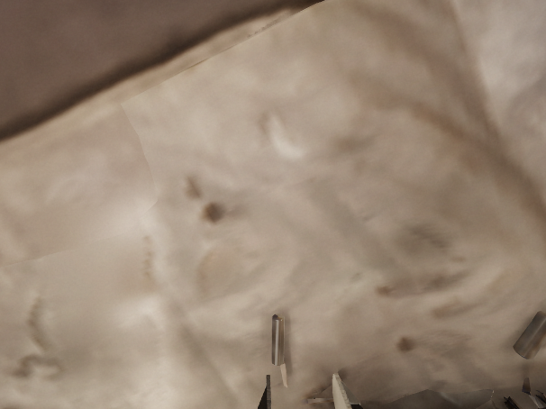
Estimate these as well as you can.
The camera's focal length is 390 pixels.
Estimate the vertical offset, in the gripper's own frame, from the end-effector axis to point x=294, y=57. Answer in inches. 2.5 inches up
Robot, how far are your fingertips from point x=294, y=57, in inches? 2.5 inches
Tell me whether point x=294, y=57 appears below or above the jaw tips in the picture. Above
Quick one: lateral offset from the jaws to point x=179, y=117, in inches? 1.0 inches left
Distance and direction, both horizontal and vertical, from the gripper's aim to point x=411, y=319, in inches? 1.0 inches right / 0.3 inches up
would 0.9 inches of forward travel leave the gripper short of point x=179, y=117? No
